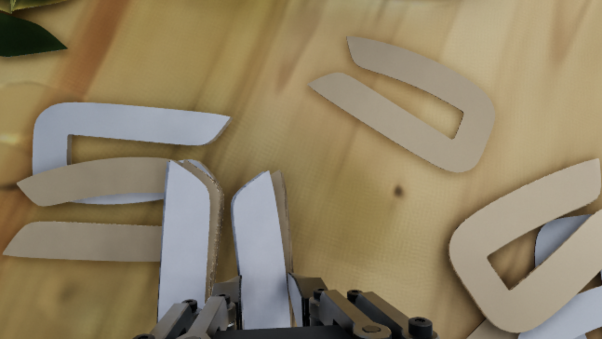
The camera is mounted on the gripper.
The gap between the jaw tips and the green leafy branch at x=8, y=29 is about 23.2 centimeters.
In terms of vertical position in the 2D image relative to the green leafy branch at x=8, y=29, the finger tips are further down.
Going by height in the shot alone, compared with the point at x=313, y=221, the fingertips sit lower.
